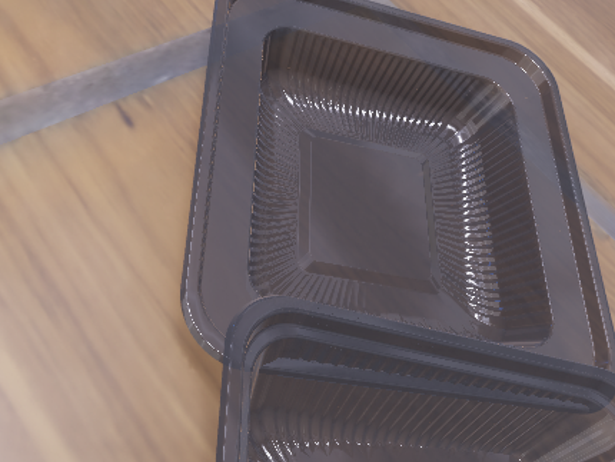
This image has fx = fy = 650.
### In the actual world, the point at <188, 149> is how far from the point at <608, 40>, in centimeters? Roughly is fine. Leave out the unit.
29

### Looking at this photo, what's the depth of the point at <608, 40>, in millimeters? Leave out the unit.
398

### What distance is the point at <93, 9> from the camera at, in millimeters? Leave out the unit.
265

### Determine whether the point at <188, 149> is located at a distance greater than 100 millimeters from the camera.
Yes.

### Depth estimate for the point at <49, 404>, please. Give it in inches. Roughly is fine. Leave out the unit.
7

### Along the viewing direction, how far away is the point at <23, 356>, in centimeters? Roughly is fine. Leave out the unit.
19

